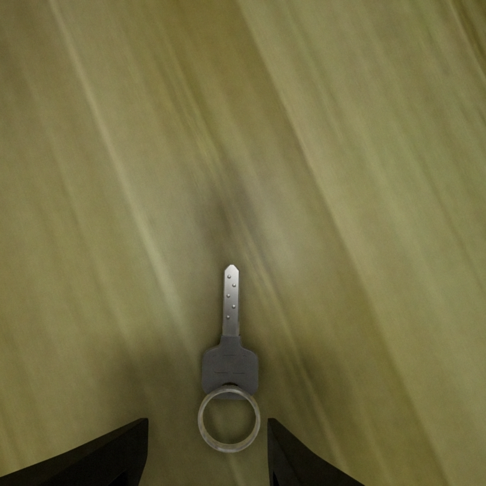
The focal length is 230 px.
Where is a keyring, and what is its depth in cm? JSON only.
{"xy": [220, 362], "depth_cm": 10.6}
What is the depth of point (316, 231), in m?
0.112
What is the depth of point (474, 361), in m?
0.107
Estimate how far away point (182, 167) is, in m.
0.115
